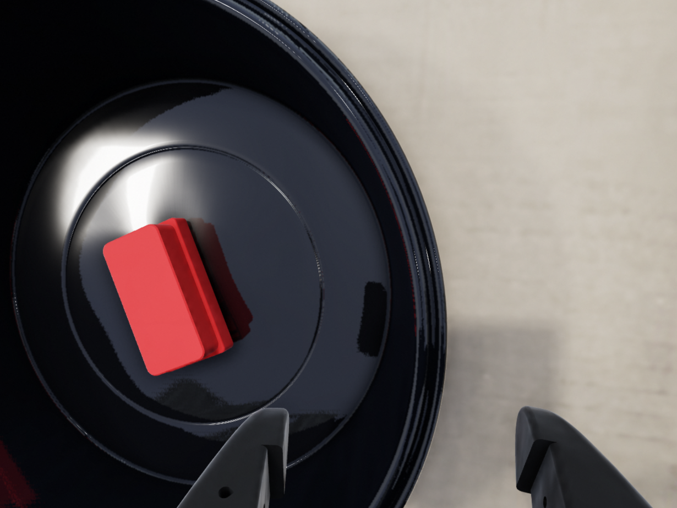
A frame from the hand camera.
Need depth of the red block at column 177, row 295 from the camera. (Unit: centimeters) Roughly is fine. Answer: About 11 cm.
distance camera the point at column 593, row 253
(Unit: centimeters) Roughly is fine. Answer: About 11 cm.
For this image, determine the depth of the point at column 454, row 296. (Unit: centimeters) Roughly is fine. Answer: About 12 cm.
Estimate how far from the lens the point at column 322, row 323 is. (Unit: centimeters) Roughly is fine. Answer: About 13 cm.
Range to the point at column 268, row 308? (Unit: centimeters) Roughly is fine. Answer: About 13 cm.
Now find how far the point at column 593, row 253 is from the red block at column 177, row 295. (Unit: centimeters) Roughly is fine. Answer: About 10 cm.
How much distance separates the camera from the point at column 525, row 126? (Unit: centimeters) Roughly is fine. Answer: About 11 cm.
